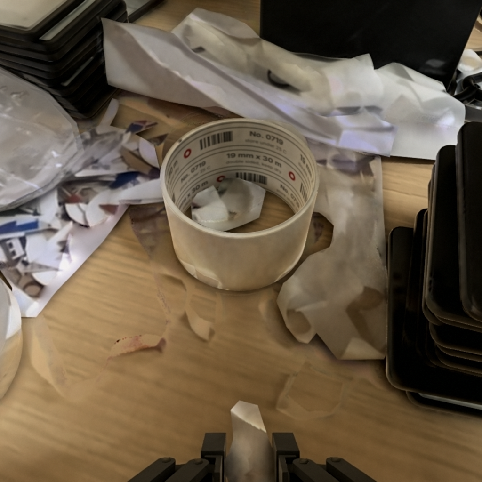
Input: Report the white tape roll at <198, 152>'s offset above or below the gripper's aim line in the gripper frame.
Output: 0.146 meters up
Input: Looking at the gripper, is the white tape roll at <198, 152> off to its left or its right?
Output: left
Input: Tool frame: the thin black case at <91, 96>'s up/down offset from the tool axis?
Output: 0.212 meters up
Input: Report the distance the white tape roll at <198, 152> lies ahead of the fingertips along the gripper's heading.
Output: 0.093 meters
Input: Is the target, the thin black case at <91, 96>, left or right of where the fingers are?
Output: left
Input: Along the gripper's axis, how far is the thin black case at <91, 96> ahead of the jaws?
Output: 0.160 meters
